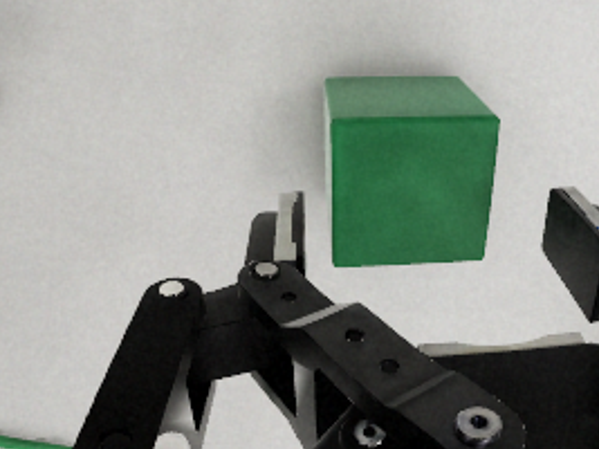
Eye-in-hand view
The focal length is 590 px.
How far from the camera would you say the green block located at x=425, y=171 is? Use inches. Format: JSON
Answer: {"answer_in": 6.7}
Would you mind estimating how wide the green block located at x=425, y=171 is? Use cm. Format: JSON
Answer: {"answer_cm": 5.1}
